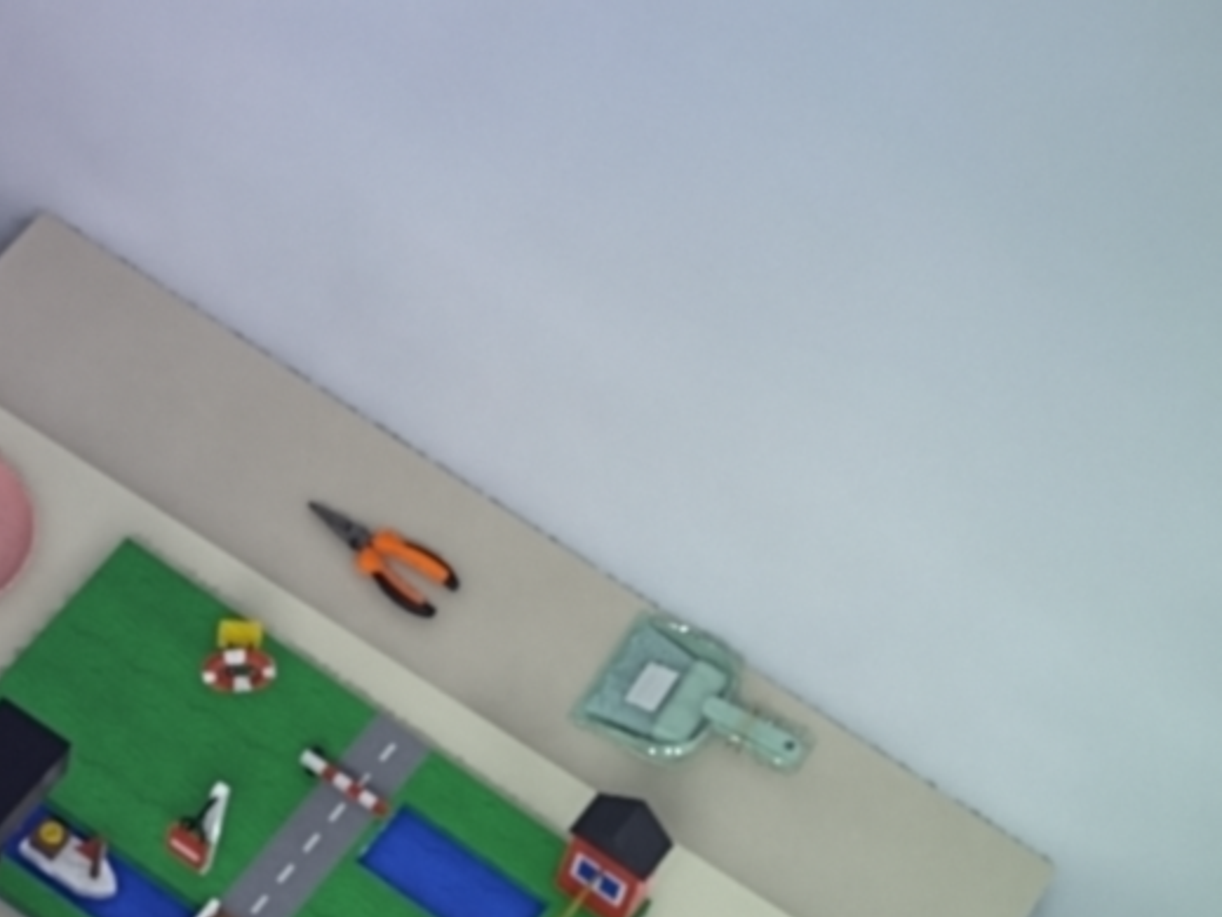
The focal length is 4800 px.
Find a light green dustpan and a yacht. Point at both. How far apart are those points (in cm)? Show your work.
Light green dustpan: pixel (647, 680), depth ≈ 444.4 cm
Yacht: pixel (81, 878), depth ≈ 426.9 cm
Difference in the image plane ≈ 54.5 cm
Depth difference = 444.4 − 426.9 = 17.5 cm
Straight-line distance = √(difference in the image plane² + depth difference²) = √(54.5² + 17.5²) = 57.2 cm
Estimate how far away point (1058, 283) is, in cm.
384.5
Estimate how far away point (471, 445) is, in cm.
451.9
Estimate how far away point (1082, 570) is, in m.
4.10
